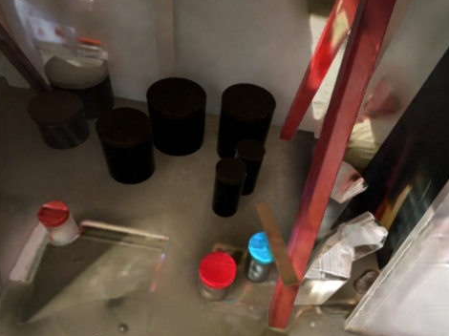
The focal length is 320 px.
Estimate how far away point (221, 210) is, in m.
1.01
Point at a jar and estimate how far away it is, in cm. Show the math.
Location: (50, 214)
Edges: (47, 203), (67, 241)
Apparent size = sqrt((67 - 47)^2 + (241 - 203)^2) = 43 px
True size: about 12.4 cm
Distance from the camera = focal length * true size / apparent size = 320 * 12.4 / 43 = 92.3 cm
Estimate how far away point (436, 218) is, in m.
0.62
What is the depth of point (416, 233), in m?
0.66
